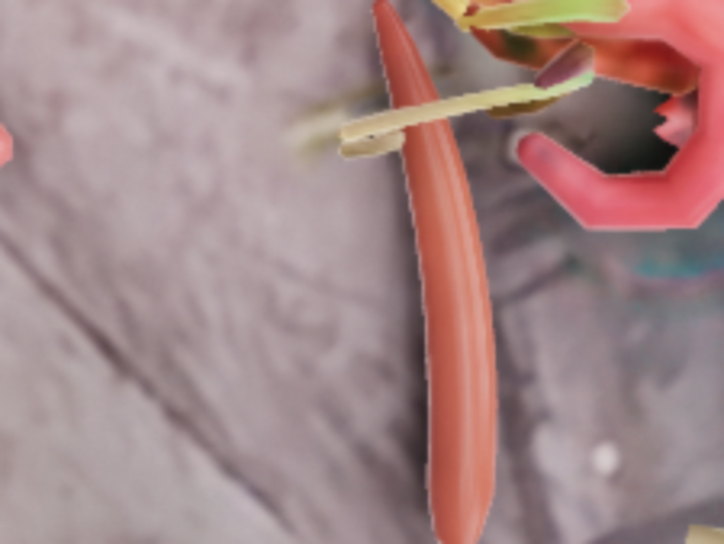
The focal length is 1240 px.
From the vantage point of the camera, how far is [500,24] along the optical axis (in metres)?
0.143

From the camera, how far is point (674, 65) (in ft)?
0.465

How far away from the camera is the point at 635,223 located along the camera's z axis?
14.7cm

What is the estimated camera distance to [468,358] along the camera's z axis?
0.149 m

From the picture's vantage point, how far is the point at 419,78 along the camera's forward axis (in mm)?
144

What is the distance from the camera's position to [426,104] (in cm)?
14.4

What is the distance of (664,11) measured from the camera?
0.449ft
